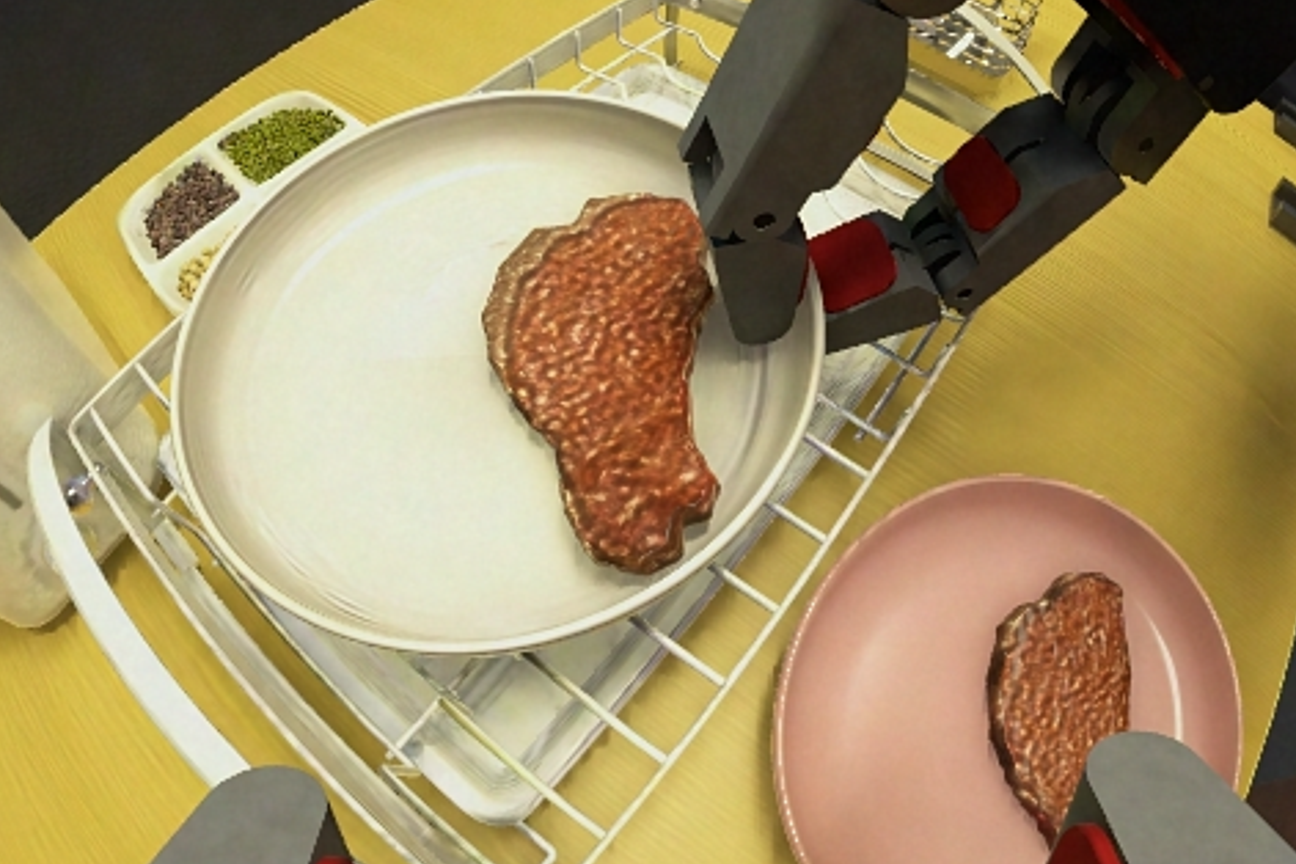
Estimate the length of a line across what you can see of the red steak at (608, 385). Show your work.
Real size ~ 5.8 cm
Opposite edges: (503, 388), (690, 383)
Size in the image = sqrt((690 - 503)**2 + (388 - 383)**2) = 187 px
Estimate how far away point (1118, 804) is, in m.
0.071
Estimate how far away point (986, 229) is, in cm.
20.2
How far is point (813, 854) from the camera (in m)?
0.227
